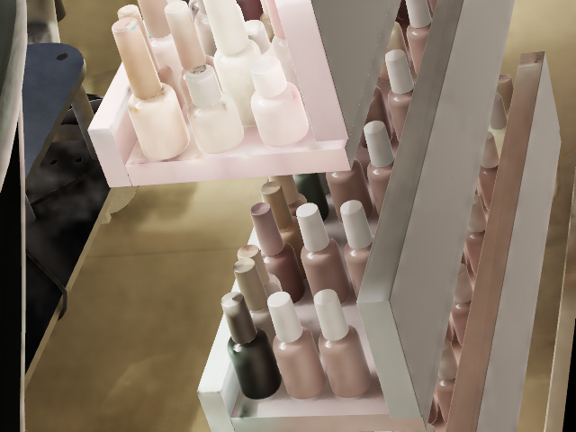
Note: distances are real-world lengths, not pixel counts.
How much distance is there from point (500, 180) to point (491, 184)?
90 mm

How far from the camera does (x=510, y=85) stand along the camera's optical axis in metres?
1.543

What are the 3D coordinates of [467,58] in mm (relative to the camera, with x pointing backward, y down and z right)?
(-1236, -109, 125)

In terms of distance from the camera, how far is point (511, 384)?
4.304ft

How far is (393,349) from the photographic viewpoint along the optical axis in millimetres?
1022

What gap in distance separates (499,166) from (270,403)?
40.2 centimetres

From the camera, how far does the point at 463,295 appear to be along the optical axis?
1.359 metres

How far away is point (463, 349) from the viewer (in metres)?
1.257

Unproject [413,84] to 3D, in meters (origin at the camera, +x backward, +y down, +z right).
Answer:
(-1.255, -0.093, 0.088)

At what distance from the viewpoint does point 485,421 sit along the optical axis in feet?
3.999

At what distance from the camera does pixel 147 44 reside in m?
0.972

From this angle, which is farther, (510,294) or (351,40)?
(510,294)

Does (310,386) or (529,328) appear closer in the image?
(310,386)

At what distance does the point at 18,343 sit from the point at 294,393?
0.298 m

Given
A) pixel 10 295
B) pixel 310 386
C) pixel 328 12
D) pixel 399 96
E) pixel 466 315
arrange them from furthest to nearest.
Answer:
pixel 466 315, pixel 399 96, pixel 310 386, pixel 328 12, pixel 10 295

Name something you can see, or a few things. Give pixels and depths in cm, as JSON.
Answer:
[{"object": "polish bottle", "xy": [166, 139], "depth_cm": 96.1}]

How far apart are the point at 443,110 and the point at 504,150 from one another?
291 mm

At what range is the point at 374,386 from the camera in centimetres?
108.5
